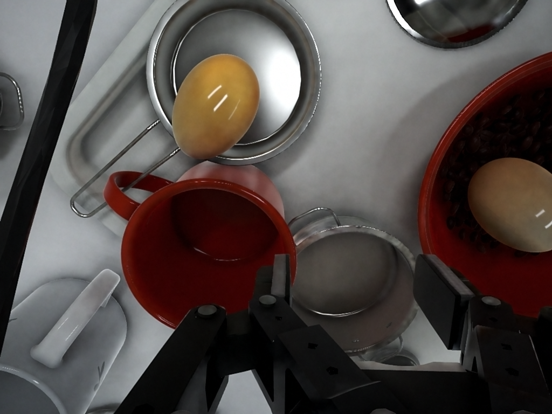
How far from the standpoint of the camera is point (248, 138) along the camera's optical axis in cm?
25.4

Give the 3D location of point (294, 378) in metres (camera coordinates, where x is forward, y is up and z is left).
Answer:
(0.096, -0.043, -0.005)

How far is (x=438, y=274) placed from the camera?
14.1 centimetres

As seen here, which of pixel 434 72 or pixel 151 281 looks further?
pixel 434 72

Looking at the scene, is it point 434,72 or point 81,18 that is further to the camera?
point 434,72

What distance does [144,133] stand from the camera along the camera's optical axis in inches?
8.90

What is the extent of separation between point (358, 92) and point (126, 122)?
0.506 feet

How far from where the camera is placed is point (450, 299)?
131mm

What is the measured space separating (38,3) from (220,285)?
0.21 meters

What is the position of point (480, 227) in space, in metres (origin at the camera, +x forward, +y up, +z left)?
(0.263, -0.014, -0.142)

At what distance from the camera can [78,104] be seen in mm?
223

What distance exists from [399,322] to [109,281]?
19.7cm

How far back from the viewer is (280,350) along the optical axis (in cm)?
9.6

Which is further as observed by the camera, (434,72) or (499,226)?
(434,72)

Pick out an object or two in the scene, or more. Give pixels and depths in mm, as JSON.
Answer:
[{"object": "egg", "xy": [522, 200], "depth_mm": 195}]

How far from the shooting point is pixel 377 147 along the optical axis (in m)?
0.26

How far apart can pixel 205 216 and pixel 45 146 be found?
195 mm

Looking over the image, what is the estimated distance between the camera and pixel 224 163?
0.23 metres
